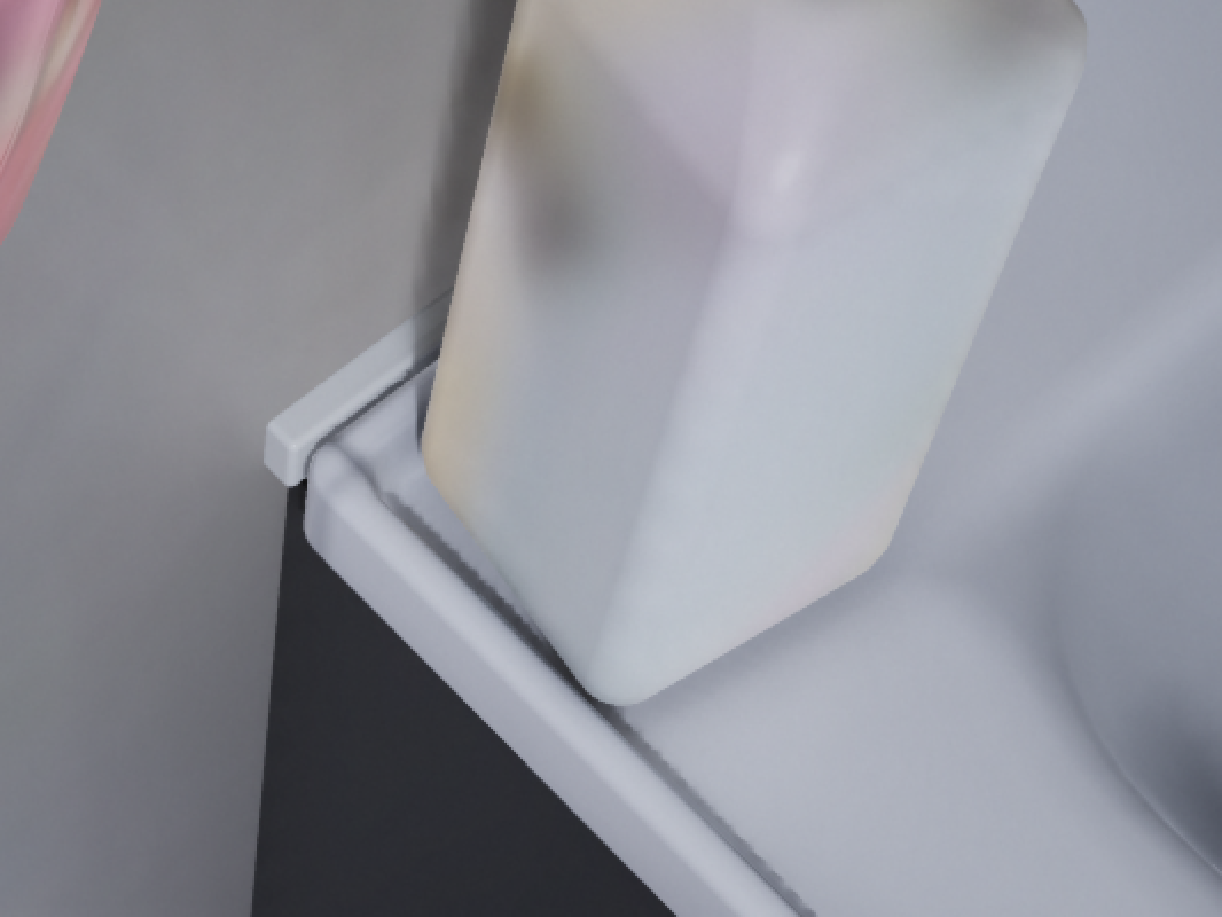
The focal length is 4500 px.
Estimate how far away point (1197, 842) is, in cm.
104.2
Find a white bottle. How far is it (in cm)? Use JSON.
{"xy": [686, 477], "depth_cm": 88.7}
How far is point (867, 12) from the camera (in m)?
0.81
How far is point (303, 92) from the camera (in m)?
0.90
